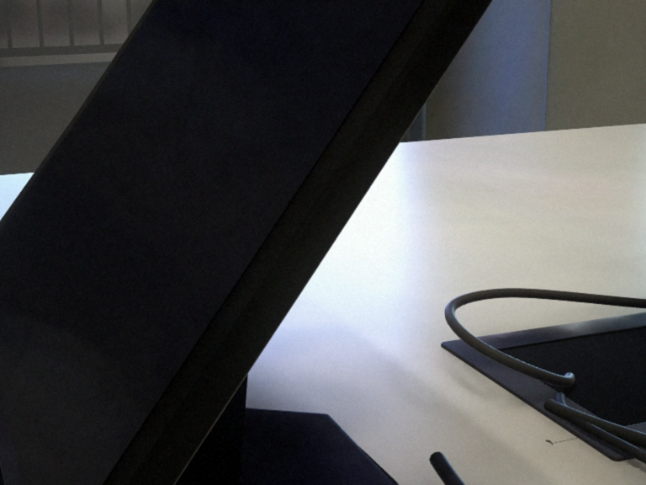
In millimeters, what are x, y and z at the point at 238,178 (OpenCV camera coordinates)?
(-23, -17, 303)

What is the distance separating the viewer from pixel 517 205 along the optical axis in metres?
0.830

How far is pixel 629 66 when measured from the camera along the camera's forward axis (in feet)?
8.028

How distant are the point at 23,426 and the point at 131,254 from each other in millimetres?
60

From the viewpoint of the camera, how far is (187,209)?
323 millimetres

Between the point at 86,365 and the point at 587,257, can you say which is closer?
the point at 86,365

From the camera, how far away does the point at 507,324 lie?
1.877 feet

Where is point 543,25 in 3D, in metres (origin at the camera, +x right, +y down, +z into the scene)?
(0.468, -0.459, 2.364)

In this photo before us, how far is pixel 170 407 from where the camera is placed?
26.1cm

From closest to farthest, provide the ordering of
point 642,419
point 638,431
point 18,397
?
point 18,397 → point 638,431 → point 642,419

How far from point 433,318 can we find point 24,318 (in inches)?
9.94

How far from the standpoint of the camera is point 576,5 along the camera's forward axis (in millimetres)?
2359

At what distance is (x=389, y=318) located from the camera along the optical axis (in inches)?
22.99

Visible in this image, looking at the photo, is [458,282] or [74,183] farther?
[458,282]

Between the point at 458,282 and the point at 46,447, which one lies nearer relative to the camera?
the point at 46,447

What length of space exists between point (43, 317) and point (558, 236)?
1.457 ft

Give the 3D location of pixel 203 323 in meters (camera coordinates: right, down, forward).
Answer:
(-0.029, 0.019, 0.269)

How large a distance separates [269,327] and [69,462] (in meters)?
0.071

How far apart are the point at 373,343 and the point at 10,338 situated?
20.9 centimetres

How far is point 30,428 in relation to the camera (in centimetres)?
32.7

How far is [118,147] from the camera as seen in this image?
41.1 centimetres

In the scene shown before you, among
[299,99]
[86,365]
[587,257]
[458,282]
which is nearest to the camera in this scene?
[299,99]

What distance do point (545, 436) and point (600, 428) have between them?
0.073ft
